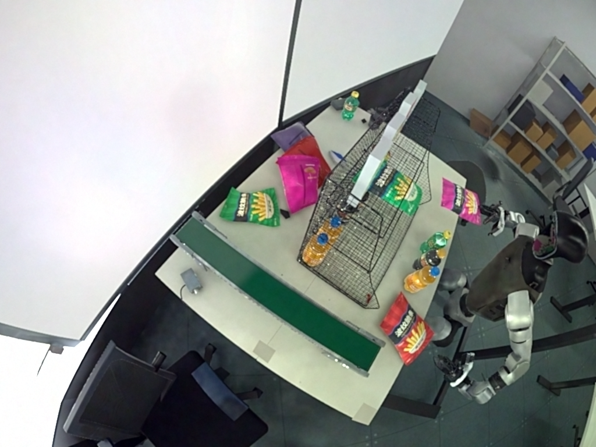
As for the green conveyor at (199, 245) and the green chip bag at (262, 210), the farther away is the green chip bag.
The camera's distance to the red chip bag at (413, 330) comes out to 70 centimeters.
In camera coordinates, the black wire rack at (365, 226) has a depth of 49 centimeters.
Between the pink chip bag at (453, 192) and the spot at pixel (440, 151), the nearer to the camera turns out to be the pink chip bag at (453, 192).
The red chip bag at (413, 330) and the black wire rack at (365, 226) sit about 45 centimeters from each other.
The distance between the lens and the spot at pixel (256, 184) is 92 centimeters.
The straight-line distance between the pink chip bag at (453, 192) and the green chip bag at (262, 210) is 65 centimeters.
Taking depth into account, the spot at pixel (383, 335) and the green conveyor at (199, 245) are 62 centimeters apart.
